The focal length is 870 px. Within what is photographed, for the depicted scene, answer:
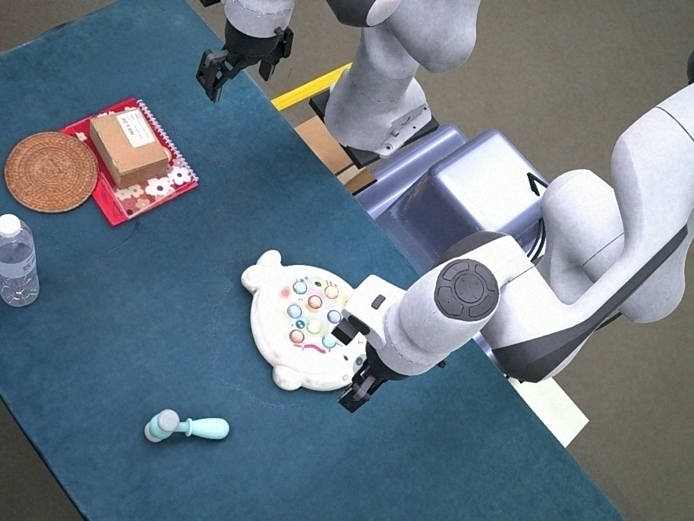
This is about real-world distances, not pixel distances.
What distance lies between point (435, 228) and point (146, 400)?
2.259 ft

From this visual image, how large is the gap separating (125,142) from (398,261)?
0.527m

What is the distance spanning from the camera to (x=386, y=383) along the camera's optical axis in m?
1.491

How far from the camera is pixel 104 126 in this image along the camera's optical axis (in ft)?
4.914

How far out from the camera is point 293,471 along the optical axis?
1.386 meters

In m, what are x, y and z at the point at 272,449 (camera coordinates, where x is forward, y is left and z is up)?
(1.392, 0.119, -0.301)

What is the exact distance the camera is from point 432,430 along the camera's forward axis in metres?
1.475

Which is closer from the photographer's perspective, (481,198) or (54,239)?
(54,239)

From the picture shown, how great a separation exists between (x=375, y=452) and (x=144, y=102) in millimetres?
761

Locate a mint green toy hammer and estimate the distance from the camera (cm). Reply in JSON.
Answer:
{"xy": [161, 428], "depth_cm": 129.1}

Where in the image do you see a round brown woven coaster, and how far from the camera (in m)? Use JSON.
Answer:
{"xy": [54, 180], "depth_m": 1.491}

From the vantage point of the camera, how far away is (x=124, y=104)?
1.590 metres

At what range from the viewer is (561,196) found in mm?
1282

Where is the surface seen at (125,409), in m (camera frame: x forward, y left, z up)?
(1.361, 0.345, -0.233)

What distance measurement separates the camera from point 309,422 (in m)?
1.427

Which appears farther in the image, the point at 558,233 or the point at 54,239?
the point at 54,239

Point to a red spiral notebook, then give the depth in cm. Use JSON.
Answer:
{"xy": [111, 203], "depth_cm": 150.1}

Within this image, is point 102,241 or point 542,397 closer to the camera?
point 102,241

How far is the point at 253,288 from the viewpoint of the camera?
4.822 feet

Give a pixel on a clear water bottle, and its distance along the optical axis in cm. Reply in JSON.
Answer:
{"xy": [20, 267], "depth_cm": 127.4}

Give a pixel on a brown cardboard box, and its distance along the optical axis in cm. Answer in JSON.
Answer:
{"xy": [124, 136], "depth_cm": 149.9}

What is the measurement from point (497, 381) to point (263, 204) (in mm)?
525
